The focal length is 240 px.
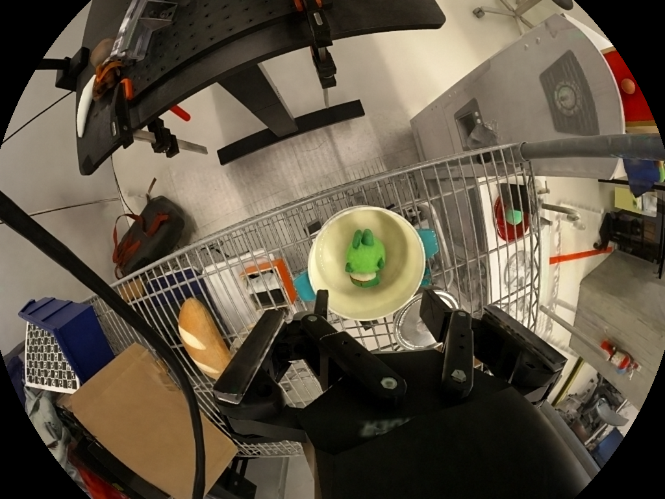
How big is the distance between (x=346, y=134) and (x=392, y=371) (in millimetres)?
1003

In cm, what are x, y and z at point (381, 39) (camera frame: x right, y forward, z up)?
(22.9, 79.7, 98.1)

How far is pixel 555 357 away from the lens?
0.204ft

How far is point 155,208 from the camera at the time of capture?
88.1 cm

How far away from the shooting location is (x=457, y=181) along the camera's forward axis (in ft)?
2.165

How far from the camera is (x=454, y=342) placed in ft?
0.283

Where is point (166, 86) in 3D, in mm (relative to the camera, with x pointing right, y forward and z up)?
(-214, 205, 210)

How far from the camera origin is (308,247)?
1.047m

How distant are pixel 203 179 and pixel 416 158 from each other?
0.965 m

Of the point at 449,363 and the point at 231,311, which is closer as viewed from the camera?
the point at 449,363

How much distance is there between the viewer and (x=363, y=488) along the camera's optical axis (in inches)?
1.13

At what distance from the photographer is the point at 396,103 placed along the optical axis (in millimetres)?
887

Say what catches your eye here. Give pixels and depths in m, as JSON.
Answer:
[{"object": "green plush toy", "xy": [371, 253], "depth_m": 0.262}, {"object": "blue bin", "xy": [93, 353], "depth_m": 0.281}, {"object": "rucksack", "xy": [160, 224], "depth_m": 0.813}]

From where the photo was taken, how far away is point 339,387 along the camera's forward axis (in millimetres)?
75

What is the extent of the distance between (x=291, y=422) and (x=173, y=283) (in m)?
0.886

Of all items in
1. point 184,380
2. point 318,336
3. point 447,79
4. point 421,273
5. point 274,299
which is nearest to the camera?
point 184,380

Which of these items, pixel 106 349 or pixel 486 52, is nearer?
pixel 106 349

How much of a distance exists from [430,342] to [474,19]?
1.624 m
